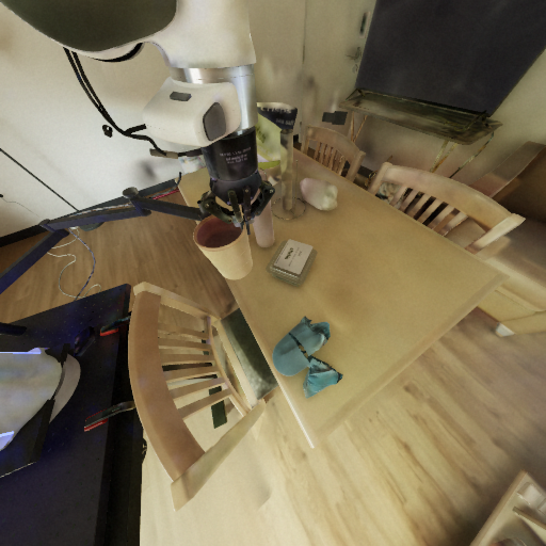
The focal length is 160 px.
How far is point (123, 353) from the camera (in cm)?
43.7
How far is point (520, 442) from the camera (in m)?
0.813
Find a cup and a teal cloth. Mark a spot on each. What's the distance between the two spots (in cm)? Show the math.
Cup: at (231, 251), depth ~ 31.5 cm
Teal cloth: at (319, 380), depth ~ 34.1 cm
Offset in the image plane ~ 31.7 cm
Depth offset = 34.1 - 31.5 = 2.6 cm
Straight-line distance = sqrt(offset in the image plane**2 + depth offset**2) = sqrt(31.7**2 + 2.6**2) = 31.8 cm
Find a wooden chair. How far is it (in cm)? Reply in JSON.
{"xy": [471, 199], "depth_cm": 55.6}
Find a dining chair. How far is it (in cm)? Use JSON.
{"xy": [189, 480], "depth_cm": 26.3}
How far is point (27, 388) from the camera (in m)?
0.322
